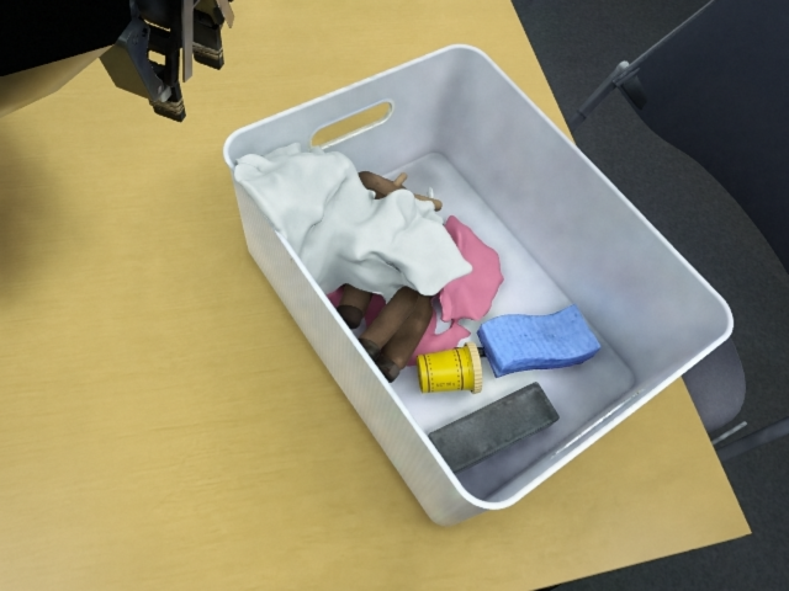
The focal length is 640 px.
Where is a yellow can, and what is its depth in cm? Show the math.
Location: (448, 368)
Edges: (417, 372), (473, 367)
Span in pixels = sqrt((473 - 417)^2 + (372 - 367)^2) = 56 px
True span: about 5.7 cm
Depth = focal length * true span / span in pixels = 640 * 5.7 / 56 = 65.1 cm
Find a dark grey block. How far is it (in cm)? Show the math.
Location: (503, 413)
Edges: (483, 406), (504, 449)
Span in pixels = sqrt((504 - 483)^2 + (449 - 406)^2) = 48 px
True span: about 4.3 cm
Depth = focal length * true span / span in pixels = 640 * 4.3 / 48 = 57.3 cm
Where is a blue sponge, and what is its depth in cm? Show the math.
Location: (501, 336)
Edges: (483, 349), (591, 332)
Span in pixels = sqrt((591 - 483)^2 + (349 - 332)^2) = 109 px
True span: about 11.5 cm
Depth = focal length * true span / span in pixels = 640 * 11.5 / 109 = 67.5 cm
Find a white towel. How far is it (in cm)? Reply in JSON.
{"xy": [335, 233], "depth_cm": 57.0}
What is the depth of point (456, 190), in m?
0.762
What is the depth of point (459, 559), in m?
0.569
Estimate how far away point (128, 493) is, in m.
0.559
